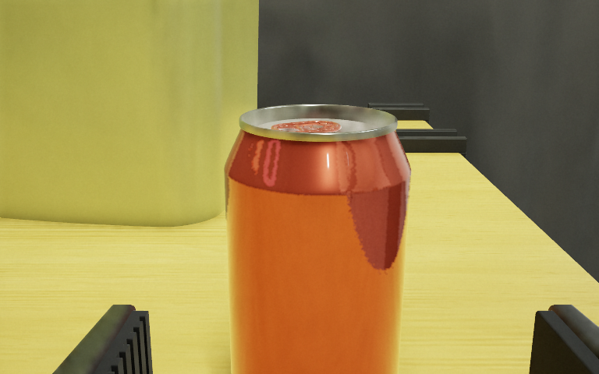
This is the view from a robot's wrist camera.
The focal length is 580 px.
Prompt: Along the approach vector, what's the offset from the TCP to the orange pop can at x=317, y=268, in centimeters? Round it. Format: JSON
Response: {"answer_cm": 5}

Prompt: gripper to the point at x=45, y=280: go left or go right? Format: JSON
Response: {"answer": "left"}

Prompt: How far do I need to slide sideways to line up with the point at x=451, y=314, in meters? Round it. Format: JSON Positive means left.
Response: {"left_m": -0.07}

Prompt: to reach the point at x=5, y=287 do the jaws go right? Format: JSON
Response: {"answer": false}

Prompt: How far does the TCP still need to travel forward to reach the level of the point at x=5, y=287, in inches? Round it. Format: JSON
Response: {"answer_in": 7}

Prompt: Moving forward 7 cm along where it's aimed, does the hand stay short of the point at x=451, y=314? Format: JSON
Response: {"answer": true}

